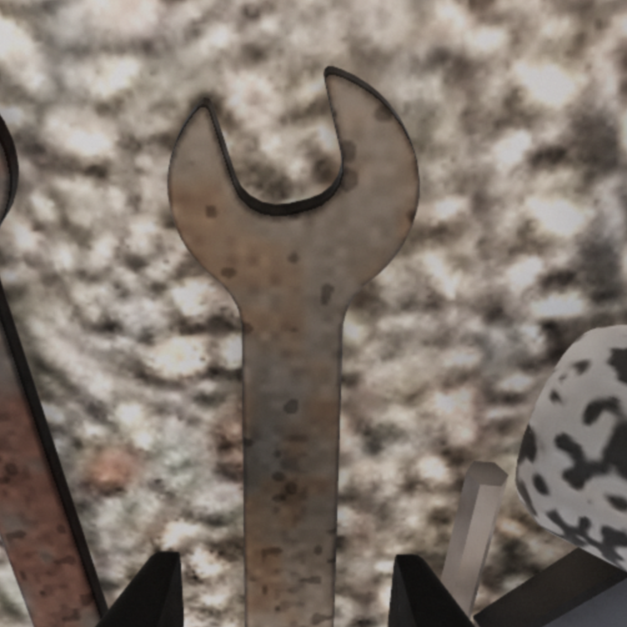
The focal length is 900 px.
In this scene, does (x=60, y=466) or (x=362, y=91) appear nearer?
(x=362, y=91)

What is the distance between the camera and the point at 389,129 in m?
0.09

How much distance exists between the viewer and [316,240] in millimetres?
98

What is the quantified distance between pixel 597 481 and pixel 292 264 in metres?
0.04

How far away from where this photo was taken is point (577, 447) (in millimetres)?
93

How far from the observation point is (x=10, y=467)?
0.370ft

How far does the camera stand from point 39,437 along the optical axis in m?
0.11

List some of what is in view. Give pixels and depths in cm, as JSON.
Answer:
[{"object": "thin rod", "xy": [476, 538], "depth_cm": 11.9}, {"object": "rusty brown wrench", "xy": [35, 517], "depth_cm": 11.7}]

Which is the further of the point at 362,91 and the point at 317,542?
the point at 317,542

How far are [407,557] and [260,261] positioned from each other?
39 mm

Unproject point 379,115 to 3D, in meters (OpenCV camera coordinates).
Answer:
(0.007, -0.020, 0.092)

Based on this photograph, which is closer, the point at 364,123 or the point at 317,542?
the point at 364,123

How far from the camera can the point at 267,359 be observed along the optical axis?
0.346ft

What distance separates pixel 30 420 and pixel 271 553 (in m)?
0.04

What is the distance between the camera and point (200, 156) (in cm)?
9.3

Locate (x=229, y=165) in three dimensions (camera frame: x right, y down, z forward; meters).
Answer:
(-0.009, -0.016, 0.095)

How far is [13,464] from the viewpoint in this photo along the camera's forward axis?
112 millimetres

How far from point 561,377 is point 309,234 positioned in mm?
31
